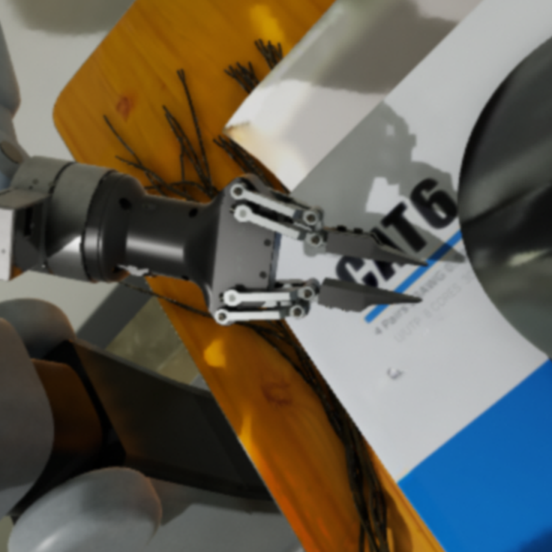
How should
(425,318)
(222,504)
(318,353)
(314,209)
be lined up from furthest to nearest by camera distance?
(222,504) → (318,353) → (425,318) → (314,209)

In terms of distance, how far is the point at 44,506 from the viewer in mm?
726

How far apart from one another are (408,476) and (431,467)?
0.62 inches

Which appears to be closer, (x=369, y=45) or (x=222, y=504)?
(x=369, y=45)

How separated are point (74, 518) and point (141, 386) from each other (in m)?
0.248

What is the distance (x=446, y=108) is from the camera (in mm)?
557

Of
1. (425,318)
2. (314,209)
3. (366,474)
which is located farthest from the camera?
(366,474)

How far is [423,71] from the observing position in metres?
0.572

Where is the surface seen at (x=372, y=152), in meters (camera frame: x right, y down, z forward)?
(0.068, -0.087, 0.581)

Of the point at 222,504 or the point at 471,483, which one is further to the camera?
the point at 222,504

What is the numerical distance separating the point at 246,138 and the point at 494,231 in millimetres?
424

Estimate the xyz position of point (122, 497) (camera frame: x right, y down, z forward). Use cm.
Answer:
(-13.7, 19.7, 74.0)

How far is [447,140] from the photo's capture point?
552 millimetres

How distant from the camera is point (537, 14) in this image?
1.755ft

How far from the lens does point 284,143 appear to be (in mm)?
842

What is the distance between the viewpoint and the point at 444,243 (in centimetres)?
54.0

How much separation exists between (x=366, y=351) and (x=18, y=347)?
33.9 cm

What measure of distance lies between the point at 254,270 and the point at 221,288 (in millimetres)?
24

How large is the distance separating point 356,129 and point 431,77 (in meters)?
0.063

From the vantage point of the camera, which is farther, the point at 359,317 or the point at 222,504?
the point at 222,504

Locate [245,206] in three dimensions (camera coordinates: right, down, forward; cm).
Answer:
(-1.8, -4.1, 48.5)

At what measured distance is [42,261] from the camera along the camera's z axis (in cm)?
50.6

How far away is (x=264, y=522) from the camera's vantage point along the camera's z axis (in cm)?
106.9
